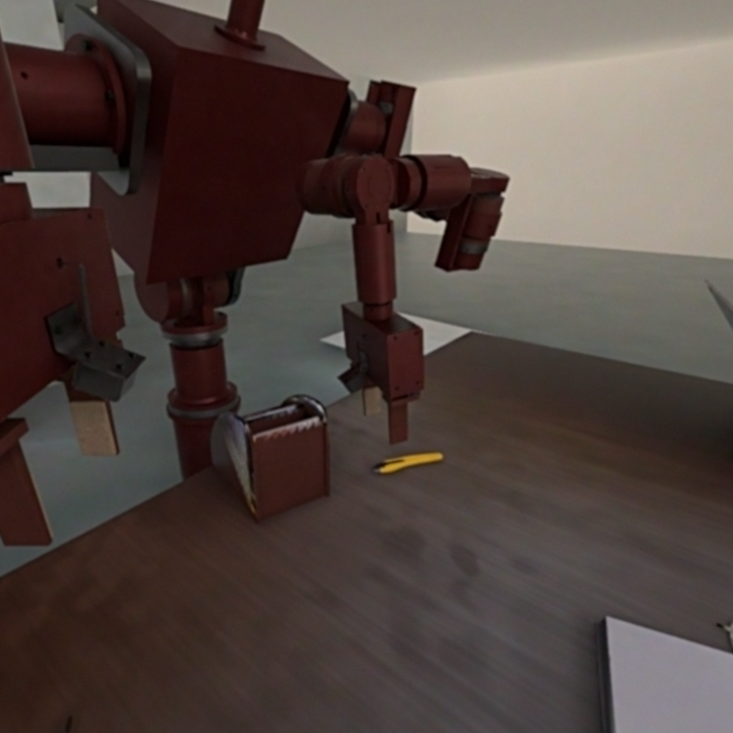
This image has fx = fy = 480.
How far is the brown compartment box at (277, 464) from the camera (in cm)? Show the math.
Actual span ≈ 12.4 cm
Endpoints: (263, 410), (289, 510)
Apparent span = √((289 - 263)² + (510 - 410)²) = 103 px
Distance from the camera = focal length · actual span / apparent span = 480 · 12.4 / 103 = 57.8 cm
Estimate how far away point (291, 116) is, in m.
0.65
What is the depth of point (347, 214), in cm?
52.2
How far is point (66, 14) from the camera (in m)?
0.53
